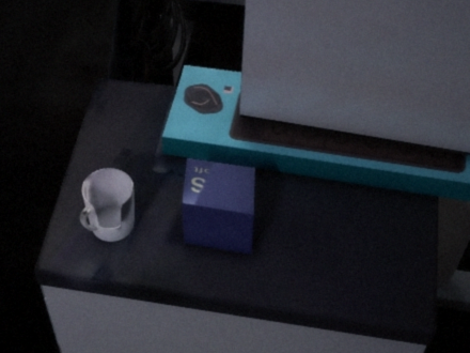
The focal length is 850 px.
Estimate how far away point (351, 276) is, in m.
1.160
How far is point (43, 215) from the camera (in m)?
1.964
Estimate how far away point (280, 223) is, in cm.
121.9
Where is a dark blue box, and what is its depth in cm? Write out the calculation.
Pixel: (215, 216)
Edges: (214, 248), (224, 163)
Span in the image = √((224 − 214)² + (248 − 163)²) = 86 px
Physical span ≈ 12.0 cm
Depth = focal length × physical span ÷ span in the image = 850 × 12.0 ÷ 86 = 118.6 cm
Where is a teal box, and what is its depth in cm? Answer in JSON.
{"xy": [425, 170], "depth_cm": 120.2}
